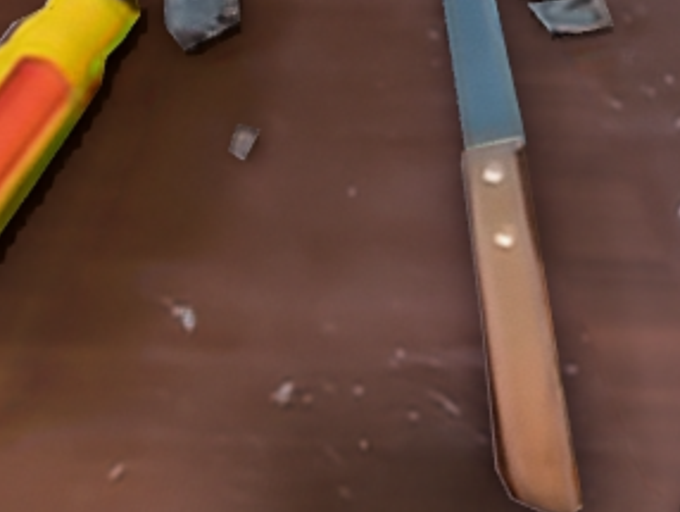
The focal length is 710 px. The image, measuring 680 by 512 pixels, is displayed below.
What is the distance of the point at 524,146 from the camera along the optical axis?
0.725 feet

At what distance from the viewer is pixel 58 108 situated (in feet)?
0.781

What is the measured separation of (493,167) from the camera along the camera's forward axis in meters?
0.218

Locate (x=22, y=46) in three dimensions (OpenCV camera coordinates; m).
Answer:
(-0.090, -0.058, 0.235)

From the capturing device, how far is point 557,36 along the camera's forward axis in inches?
9.52

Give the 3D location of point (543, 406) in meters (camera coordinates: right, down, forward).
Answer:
(0.058, 0.042, 0.191)

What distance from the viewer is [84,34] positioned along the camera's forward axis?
0.243 m

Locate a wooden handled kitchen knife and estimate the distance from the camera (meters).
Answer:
[493,146], 0.221 meters

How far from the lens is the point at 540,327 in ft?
0.652

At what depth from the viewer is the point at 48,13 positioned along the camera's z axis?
9.53 inches

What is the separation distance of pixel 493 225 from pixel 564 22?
0.077 metres

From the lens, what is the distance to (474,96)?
0.764 ft

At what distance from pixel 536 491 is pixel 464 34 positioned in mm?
147
